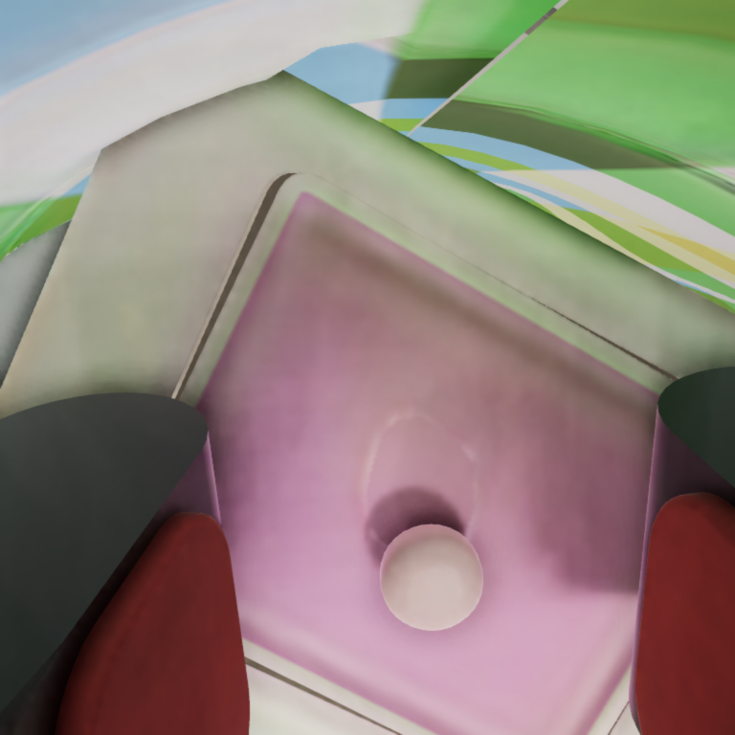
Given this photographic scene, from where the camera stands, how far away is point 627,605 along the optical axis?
0.110 m

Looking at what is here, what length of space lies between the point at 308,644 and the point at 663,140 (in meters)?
0.081

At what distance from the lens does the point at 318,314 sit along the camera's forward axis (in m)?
0.102

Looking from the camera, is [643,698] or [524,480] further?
[524,480]

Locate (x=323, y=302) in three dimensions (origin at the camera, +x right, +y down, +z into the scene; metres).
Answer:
(-0.005, -0.008, 0.102)

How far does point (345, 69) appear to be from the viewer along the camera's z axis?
0.113 meters

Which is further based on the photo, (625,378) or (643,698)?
(625,378)

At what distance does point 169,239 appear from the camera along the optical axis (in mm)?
100

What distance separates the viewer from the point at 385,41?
9.6 centimetres

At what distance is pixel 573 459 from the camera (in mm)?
106

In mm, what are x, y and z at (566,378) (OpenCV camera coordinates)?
(25, 1, 104)

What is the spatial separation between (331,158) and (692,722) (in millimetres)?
71

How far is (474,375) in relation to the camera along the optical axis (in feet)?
0.340

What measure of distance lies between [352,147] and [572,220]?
317mm

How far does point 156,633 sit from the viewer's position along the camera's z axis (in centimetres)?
6.2

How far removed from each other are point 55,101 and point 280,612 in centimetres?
7.2

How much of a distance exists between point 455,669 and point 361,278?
0.182ft

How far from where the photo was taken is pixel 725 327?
103 mm

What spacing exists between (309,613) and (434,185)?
59 millimetres

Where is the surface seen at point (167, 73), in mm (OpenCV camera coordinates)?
(-18, -26, 71)
